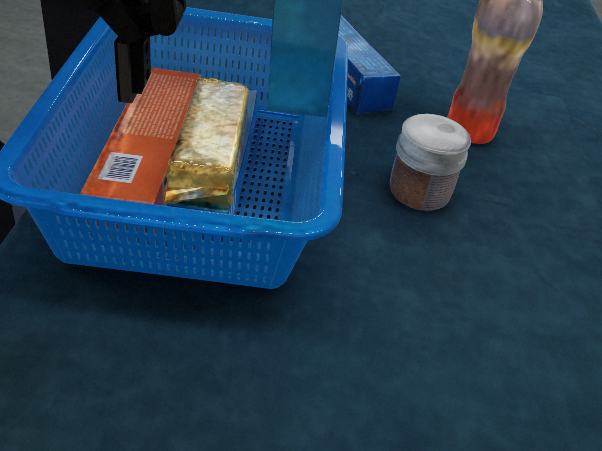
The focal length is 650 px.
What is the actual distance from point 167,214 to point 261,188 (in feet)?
0.656

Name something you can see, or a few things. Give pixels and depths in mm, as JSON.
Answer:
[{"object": "clear drink bottle", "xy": [493, 32], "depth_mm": 679}, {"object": "gold cookie pack", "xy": [206, 118], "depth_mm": 601}, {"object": "white-lidded container", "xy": [437, 187], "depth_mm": 653}, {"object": "blue cereal box", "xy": [301, 86], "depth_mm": 545}, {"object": "blue basket", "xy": [42, 140], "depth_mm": 543}]

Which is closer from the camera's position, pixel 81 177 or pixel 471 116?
pixel 81 177

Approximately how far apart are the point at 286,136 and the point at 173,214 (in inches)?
11.33

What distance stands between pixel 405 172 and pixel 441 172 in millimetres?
38

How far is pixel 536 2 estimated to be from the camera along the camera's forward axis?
0.662m

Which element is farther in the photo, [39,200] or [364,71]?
[364,71]

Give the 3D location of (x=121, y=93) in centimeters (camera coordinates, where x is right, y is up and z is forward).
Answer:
(-9.5, 7.0, 34.3)

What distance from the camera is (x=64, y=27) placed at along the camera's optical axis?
1090mm

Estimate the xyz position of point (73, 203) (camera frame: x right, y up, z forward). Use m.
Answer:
(-0.164, 0.017, 0.475)

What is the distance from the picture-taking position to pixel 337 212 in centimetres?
49.9

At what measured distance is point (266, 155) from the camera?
0.709 m

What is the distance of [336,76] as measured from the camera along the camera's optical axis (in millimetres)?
652

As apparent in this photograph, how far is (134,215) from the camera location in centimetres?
47.3

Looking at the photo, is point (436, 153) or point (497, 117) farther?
point (497, 117)

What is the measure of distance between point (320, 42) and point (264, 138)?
0.228 m

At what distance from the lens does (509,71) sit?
0.713 metres

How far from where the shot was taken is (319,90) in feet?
1.792
